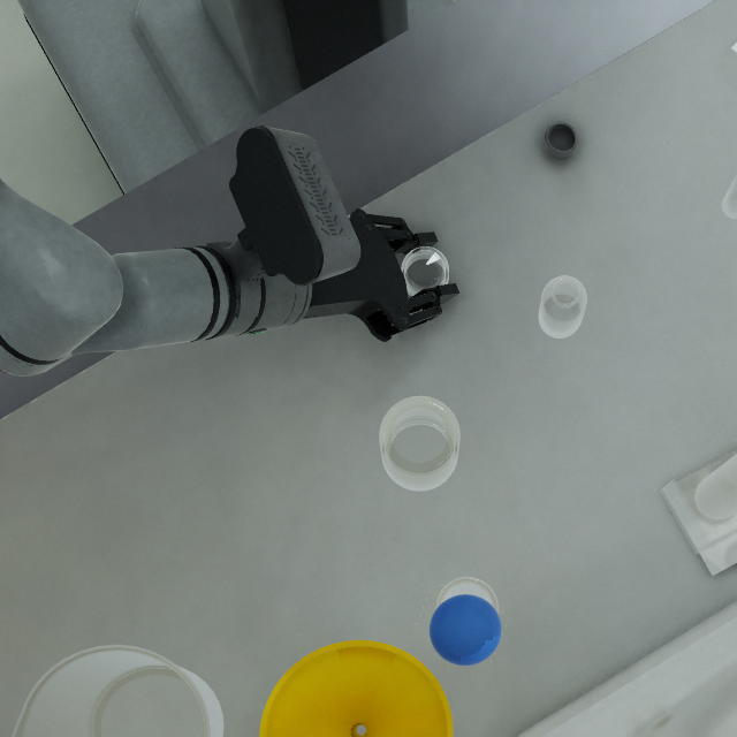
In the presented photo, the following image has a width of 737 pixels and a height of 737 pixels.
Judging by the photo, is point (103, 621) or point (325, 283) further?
point (103, 621)

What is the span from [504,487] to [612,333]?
0.135m

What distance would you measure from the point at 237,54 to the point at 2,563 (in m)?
0.625

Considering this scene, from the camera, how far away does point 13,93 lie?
1981mm

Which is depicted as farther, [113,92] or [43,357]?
[113,92]

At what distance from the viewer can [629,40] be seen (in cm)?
116.4

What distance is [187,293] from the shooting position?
91.4 centimetres

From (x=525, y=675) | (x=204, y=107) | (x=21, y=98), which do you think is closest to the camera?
(x=525, y=675)

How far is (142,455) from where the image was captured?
1114 millimetres

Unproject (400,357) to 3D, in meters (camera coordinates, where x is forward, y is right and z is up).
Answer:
(1.120, 0.023, 0.008)

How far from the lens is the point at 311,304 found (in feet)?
3.281

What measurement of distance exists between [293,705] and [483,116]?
45.9cm

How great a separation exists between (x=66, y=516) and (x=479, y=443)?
0.297 m

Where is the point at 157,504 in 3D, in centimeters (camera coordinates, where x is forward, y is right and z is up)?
(110.6, -15.0, -9.7)

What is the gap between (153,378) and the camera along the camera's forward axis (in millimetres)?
1125

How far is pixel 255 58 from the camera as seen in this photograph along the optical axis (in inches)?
56.74

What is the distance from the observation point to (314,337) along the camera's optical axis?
3.693 ft
